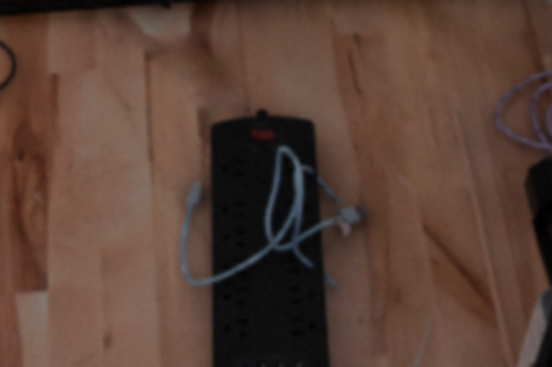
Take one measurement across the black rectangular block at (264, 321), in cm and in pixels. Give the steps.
Actual span ≈ 9.2 cm
Edges: (212, 325), (327, 317)
Apparent span = √((327 - 212)² + (325 - 317)²) = 115 px
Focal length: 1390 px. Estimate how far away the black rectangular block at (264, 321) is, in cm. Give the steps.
Distance from the camera = focal length × actual span / apparent span = 1390 × 9.2 / 115 = 111.2 cm
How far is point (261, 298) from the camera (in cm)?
112.9
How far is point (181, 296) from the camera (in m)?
1.172
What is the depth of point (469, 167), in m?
1.230
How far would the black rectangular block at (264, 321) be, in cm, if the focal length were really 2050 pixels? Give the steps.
Distance from the camera = focal length × actual span / apparent span = 2050 × 9.2 / 115 = 164.0 cm
